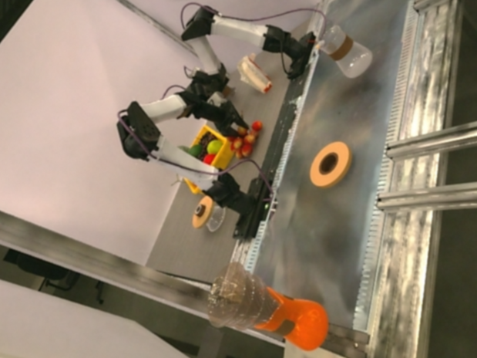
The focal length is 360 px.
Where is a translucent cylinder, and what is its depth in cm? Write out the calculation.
Pixel: (239, 295)
Endpoints: (212, 283), (265, 322)
Apparent size = sqrt((265 - 212)**2 + (322 - 283)**2) = 66 px
Physical size ~ 11.5 cm
Depth = focal length * physical size / apparent size = 360 * 11.5 / 66 = 62.7 cm
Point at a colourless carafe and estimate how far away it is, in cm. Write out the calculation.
Pixel: (345, 55)
Endpoints: (326, 32), (365, 70)
Apparent size = sqrt((365 - 326)**2 + (70 - 32)**2) = 54 px
Physical size ~ 14.8 cm
Depth = focal length * physical size / apparent size = 360 * 14.8 / 54 = 98.7 cm
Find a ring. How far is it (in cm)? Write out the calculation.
Pixel: (321, 170)
Endpoints: (317, 185), (344, 144)
Apparent size = sqrt((344 - 317)**2 + (185 - 144)**2) = 49 px
Physical size ~ 11.8 cm
Depth = focal length * physical size / apparent size = 360 * 11.8 / 49 = 86.7 cm
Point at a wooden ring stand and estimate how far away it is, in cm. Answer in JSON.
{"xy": [206, 210], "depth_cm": 121.4}
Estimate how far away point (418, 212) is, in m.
0.636
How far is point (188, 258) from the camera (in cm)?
129.9
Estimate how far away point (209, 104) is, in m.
1.187
